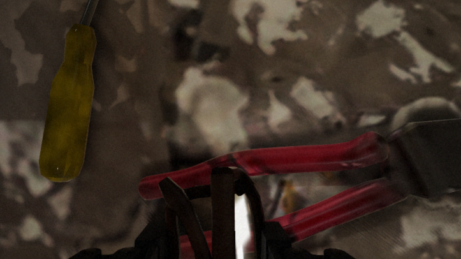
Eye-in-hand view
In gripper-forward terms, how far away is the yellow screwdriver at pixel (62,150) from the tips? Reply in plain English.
Ignoring sideways offset, the yellow screwdriver is ahead of the fingertips along the gripper's pointing direction by 0.061 metres.
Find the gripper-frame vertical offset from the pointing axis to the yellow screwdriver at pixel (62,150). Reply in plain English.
The gripper's vertical error to the yellow screwdriver at pixel (62,150), expressed in its own frame, is 0.033 metres up.
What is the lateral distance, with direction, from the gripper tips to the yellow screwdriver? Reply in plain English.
Taken left-right from the claw, the yellow screwdriver is located 0.090 metres to the left.
